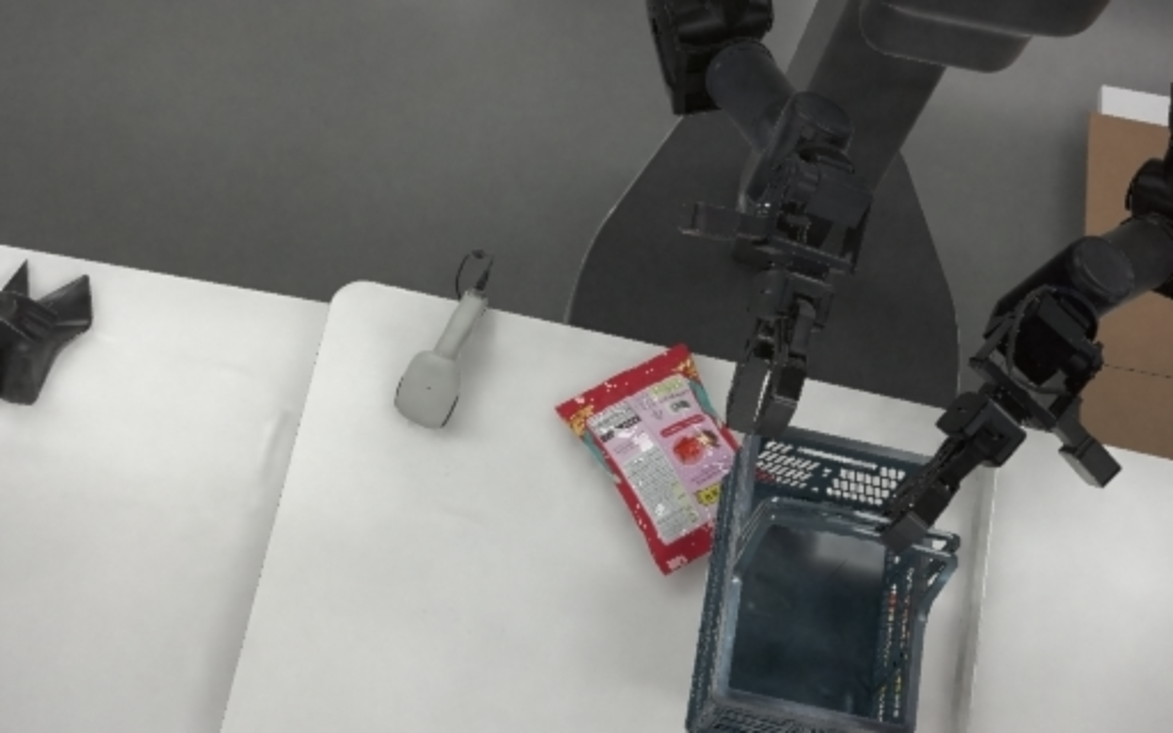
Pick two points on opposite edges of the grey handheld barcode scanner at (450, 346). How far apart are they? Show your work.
Real size ≈ 20.6 cm
Edges: (413, 421), (489, 270)
Apparent size = √((489 - 413)² + (421 - 270)²) = 169 px
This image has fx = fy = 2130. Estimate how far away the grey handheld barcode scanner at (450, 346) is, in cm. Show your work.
Distance = focal length · real size / apparent size = 2130 · 20.6 / 169 = 259.6 cm
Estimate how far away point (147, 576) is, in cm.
235.8
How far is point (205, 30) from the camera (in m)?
3.495
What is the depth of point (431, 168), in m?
3.444
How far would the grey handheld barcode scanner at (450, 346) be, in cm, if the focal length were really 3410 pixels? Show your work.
Distance = focal length · real size / apparent size = 3410 · 20.6 / 169 = 415.7 cm
